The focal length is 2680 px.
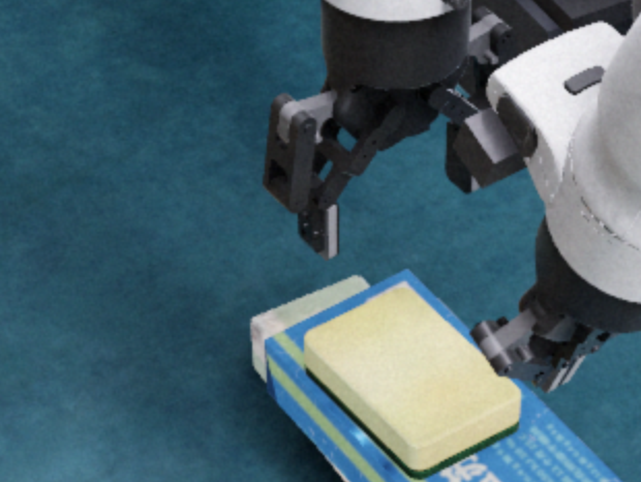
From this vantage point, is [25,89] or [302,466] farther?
[25,89]

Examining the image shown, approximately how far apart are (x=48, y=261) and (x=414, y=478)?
14.06 inches

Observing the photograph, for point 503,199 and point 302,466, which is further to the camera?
point 503,199

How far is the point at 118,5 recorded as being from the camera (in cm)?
189.2

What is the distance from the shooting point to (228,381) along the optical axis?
1.60 m

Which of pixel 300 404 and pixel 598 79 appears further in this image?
pixel 300 404

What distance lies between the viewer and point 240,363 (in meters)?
1.61

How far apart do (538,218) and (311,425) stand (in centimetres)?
27.2

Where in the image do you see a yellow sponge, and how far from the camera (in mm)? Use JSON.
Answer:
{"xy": [433, 414], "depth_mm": 1429}

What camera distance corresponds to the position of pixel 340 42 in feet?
4.37

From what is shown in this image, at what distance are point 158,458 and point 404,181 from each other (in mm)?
288

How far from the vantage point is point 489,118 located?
1215 millimetres

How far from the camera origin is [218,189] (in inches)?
68.29

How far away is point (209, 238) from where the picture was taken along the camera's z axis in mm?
1698

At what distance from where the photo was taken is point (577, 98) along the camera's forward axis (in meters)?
1.19

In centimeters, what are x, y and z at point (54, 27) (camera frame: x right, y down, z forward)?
(-18.6, -14.9, 187.4)

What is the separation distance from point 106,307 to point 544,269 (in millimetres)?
486

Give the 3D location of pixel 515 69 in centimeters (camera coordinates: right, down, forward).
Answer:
(8.7, -7.6, 120.1)
